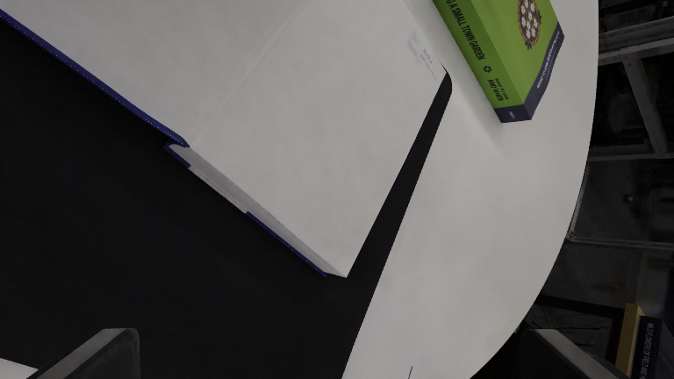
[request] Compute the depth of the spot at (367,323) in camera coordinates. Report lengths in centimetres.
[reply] The spot at (367,323) is at a depth of 43.9 centimetres.
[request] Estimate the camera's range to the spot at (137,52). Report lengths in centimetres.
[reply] The spot at (137,52) has a depth from the camera of 26.5 centimetres.
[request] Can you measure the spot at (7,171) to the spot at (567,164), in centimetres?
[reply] The spot at (567,164) lies at a distance from the spot at (7,171) of about 81.2 centimetres.
